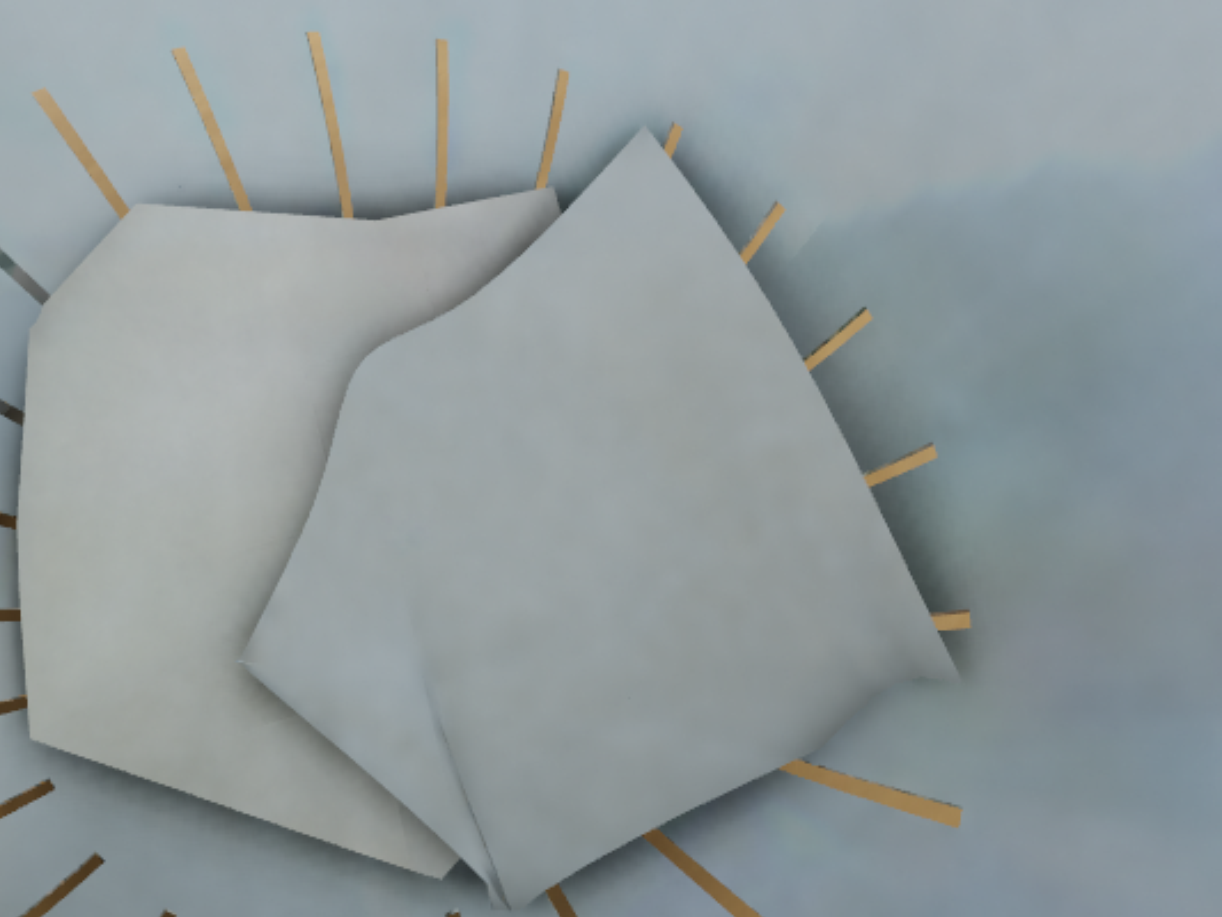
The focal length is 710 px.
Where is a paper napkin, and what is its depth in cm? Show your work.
Location: (523, 482)
Edge pixels: (274, 692), (820, 394)
Apparent size = sqrt((820 - 274)^2 + (692 - 394)^2) = 622 px
True size ≈ 12.4 cm
Distance = focal length * true size / apparent size = 710 * 12.4 / 622 = 14.2 cm
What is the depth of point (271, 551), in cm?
16.7
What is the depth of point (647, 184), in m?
0.147
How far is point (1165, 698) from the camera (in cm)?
7.8
